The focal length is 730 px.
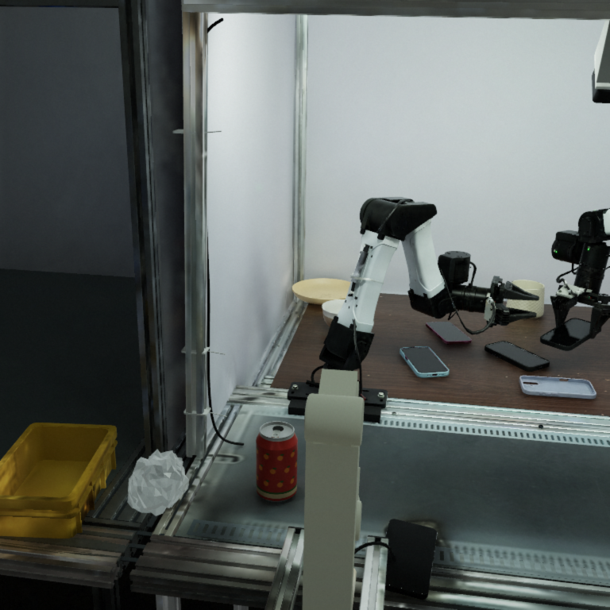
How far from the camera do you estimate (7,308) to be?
6.565ft

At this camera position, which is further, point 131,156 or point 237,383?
point 237,383

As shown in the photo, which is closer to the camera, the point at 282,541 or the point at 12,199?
the point at 282,541

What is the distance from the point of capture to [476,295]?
159.0 centimetres

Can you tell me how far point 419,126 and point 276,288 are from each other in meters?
0.615

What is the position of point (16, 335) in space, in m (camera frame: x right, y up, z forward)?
(-0.721, -0.076, 1.814)

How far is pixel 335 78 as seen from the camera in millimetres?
2051

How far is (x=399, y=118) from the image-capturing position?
2.060 metres

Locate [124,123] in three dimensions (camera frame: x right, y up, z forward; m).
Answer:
(-0.545, 0.547, 2.190)

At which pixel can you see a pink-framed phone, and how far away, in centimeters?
[453, 337], 182.7 centimeters

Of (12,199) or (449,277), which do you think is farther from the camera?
(12,199)

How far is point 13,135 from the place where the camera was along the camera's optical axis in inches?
88.85

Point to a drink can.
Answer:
(283, 478)

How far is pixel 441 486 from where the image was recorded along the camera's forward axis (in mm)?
1211

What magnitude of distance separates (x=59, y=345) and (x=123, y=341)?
0.152 meters

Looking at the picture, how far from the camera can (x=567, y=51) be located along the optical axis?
6.357 feet

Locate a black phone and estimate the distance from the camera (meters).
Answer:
(528,361), 1.689 meters

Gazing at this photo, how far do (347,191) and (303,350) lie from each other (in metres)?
0.609

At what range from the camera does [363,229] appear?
143.7cm

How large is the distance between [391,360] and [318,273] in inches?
23.72

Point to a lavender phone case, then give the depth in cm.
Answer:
(569, 390), 156.6 cm
